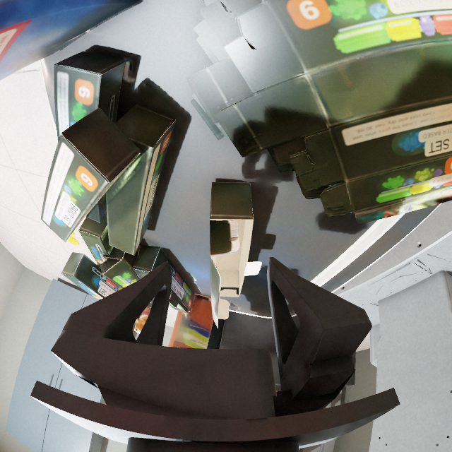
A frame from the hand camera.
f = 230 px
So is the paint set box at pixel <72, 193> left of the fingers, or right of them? left
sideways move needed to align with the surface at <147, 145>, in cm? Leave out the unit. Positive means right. -5
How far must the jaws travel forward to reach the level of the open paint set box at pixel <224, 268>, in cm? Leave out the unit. 15
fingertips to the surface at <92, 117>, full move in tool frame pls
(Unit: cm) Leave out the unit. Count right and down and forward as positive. [-8, -9, 2]
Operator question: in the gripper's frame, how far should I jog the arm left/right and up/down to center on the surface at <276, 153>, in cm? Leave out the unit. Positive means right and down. [4, -6]
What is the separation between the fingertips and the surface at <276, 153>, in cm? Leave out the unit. 8
